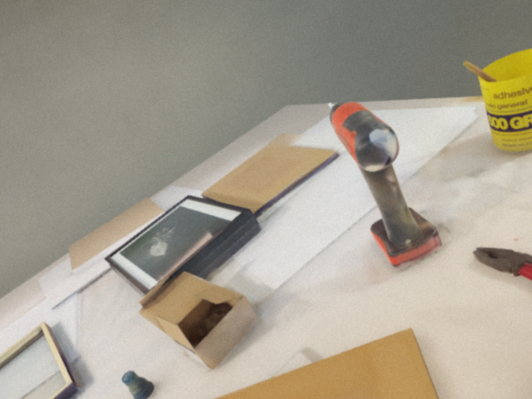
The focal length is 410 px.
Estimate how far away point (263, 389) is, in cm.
42.3
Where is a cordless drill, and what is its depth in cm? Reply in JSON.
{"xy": [361, 133], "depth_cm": 40.1}
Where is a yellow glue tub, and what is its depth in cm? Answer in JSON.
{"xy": [529, 85], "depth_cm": 52.6}
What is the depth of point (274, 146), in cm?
99.4
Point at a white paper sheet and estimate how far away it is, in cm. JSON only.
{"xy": [310, 232], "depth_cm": 65.3}
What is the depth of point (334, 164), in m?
0.823
